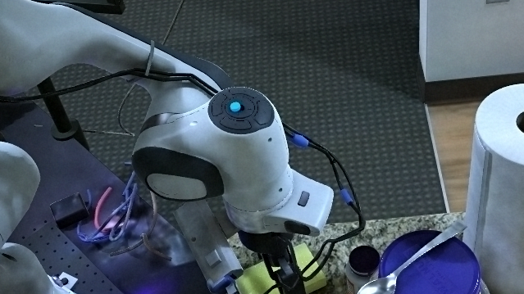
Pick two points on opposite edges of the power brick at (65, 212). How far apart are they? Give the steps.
Physical span ≈ 6.3 cm
Edges: (53, 217), (85, 204)
Apparent span = √((85 - 53)² + (217 - 204)²) = 35 px
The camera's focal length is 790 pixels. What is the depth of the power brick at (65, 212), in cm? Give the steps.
Depth = focal length · physical span / apparent span = 790 · 6.3 / 35 = 142.2 cm
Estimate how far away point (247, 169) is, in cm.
85.6
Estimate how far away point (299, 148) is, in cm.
258.4
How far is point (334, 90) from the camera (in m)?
2.75
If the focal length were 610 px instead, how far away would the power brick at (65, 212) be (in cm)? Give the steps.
Depth = focal length · physical span / apparent span = 610 · 6.3 / 35 = 109.8 cm
